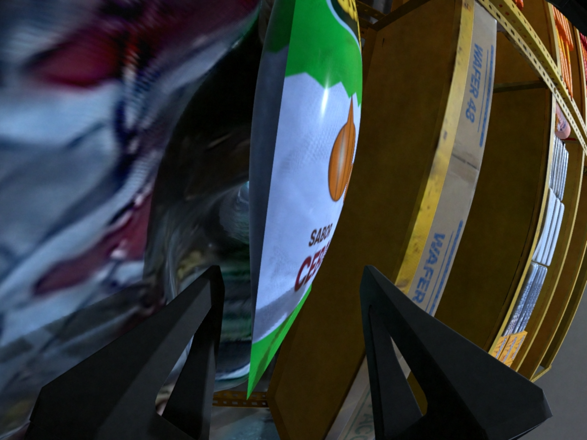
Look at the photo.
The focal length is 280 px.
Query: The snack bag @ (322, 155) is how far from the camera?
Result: I'd estimate 3.4 inches.
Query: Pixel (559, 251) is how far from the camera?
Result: I'd estimate 22.9 inches.
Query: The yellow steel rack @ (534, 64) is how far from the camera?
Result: I'd estimate 13.2 inches.
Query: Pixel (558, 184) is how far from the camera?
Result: I'd estimate 17.4 inches.
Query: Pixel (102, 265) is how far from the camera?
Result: I'd estimate 2.9 inches.
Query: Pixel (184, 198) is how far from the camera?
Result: I'd estimate 5.2 inches.
